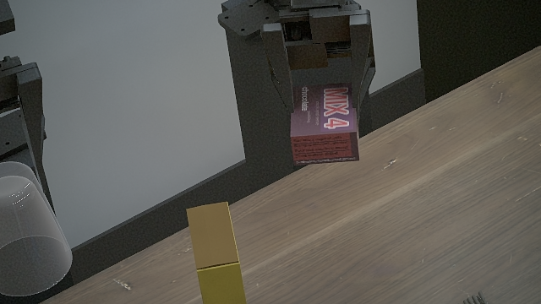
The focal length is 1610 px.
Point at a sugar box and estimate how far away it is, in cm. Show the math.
Position in the image: (217, 264)
Endpoints: (194, 259), (237, 252)
Size in the image = √((237 − 194)² + (259 − 252)²) = 44 px
True size ≈ 4.3 cm
Depth = focal length × true size / size in the image = 1610 × 4.3 / 44 = 157.3 cm
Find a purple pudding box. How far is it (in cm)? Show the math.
Position in the image: (318, 135)
Endpoints: (290, 126), (356, 121)
Size in the image = √((356 − 290)² + (126 − 121)²) = 66 px
True size ≈ 6.6 cm
Depth = focal length × true size / size in the image = 1610 × 6.6 / 66 = 161.0 cm
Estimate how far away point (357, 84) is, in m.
1.63
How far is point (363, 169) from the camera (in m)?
1.94
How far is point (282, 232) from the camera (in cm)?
186.8
